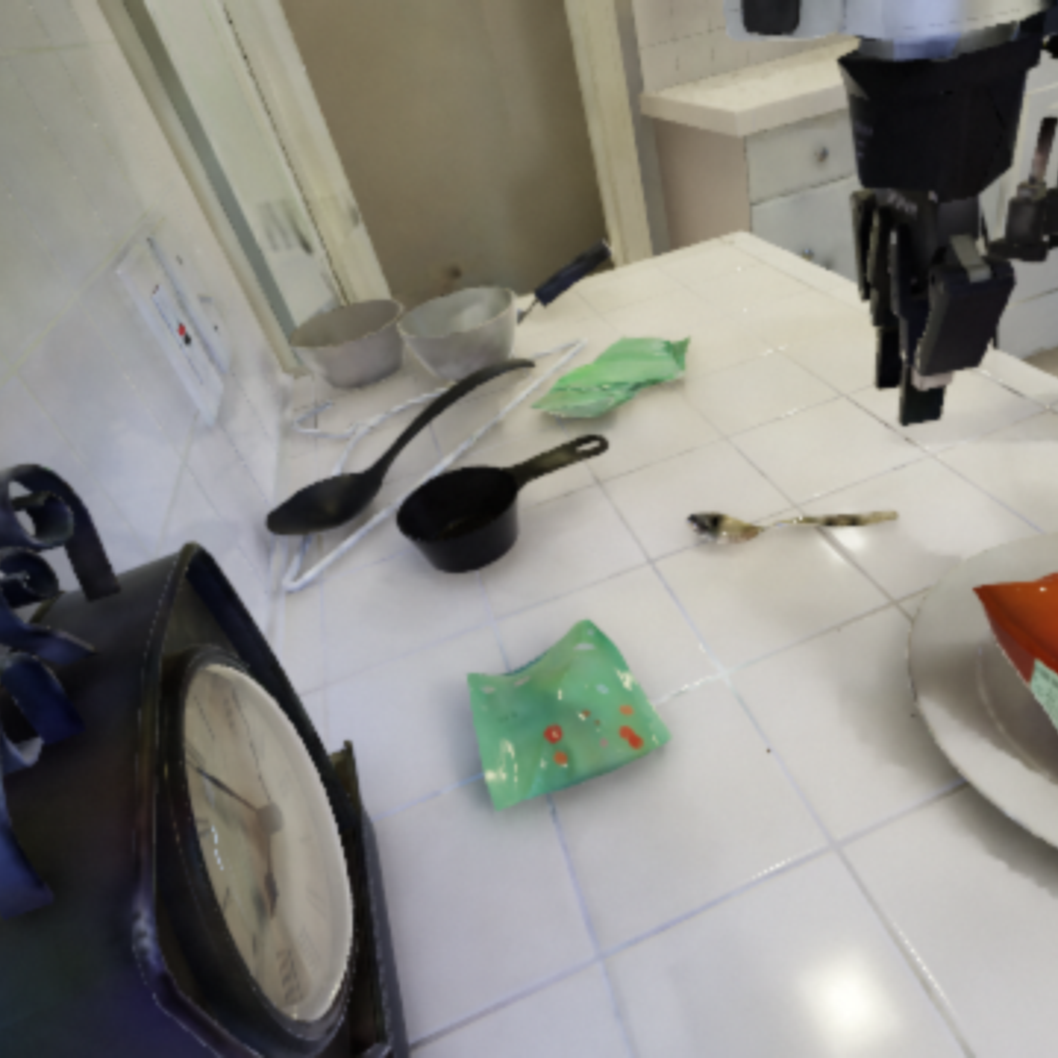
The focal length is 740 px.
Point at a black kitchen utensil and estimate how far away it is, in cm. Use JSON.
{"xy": [436, 527], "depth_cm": 56.6}
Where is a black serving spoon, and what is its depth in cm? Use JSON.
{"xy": [354, 498], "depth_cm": 62.0}
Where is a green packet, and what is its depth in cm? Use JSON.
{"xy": [536, 750], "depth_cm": 37.2}
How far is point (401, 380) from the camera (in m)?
0.82
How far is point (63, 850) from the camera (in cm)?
17.1
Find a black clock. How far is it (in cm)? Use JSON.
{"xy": [63, 847], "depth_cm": 17.2}
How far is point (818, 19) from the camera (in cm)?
29.8
